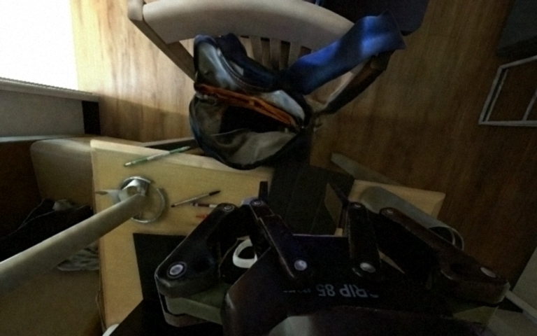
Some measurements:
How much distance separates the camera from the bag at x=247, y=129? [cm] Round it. about 46cm
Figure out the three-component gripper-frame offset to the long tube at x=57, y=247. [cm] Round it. left by 36cm; down by 14cm; forward by 7cm
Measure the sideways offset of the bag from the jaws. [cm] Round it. left by 8cm
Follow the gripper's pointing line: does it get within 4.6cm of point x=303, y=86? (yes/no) no
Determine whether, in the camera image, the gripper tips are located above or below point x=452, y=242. above
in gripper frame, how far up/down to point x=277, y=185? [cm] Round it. down by 12cm
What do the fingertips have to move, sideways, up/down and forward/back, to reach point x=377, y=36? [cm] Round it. right by 14cm; up by 17cm; forward by 18cm
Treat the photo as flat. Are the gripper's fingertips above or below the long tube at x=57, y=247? above
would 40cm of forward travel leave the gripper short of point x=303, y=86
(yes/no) no
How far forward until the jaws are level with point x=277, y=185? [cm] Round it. about 26cm
